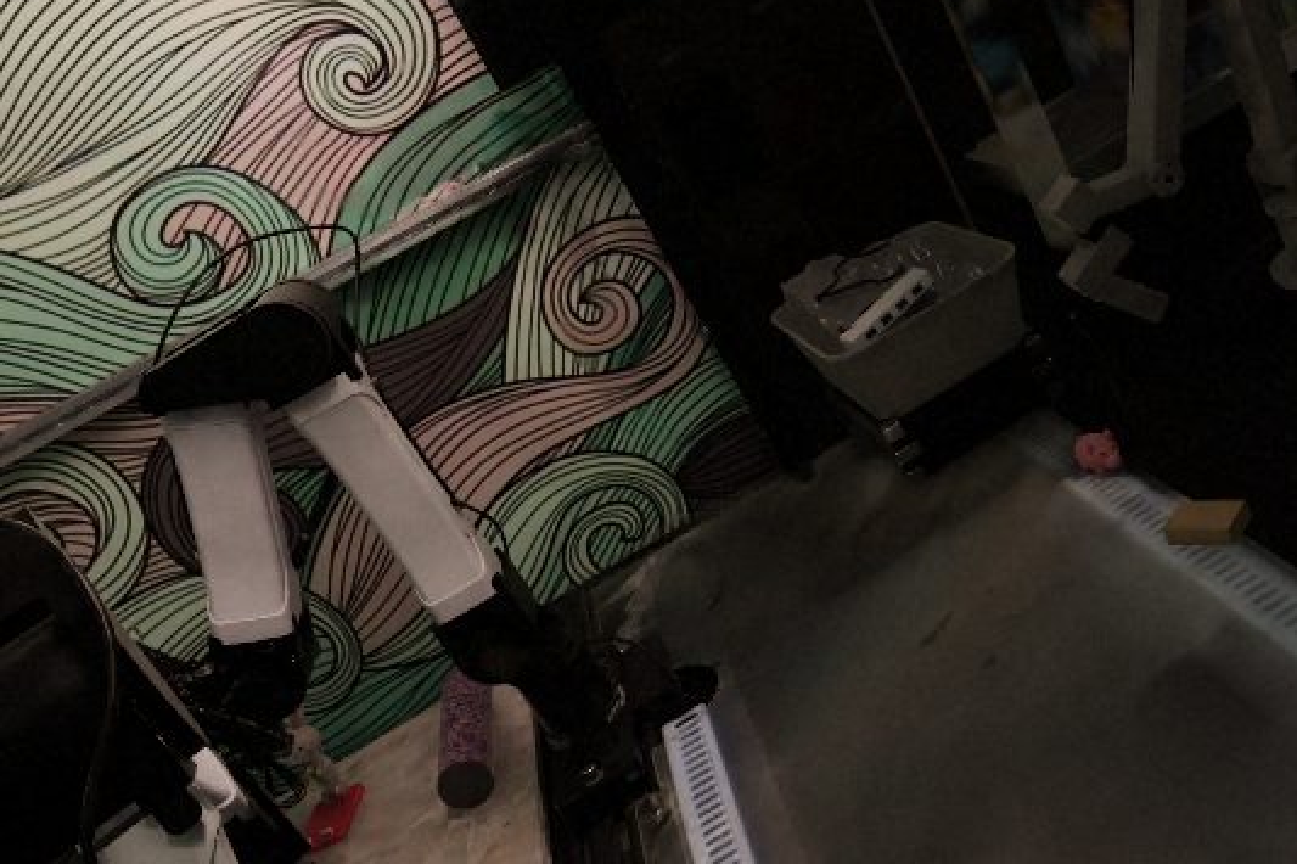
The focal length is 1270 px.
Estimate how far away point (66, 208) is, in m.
1.11
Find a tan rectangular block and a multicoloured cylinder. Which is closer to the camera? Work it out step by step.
Tan rectangular block: at (1186, 517), depth ≈ 86.7 cm
Multicoloured cylinder: at (470, 743), depth ≈ 103.4 cm
Compare the depths: 86.7 < 103.4
Closer: tan rectangular block
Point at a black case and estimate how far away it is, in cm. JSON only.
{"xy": [962, 412], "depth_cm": 112.3}
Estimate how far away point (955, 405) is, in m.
1.12
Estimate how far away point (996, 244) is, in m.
1.14
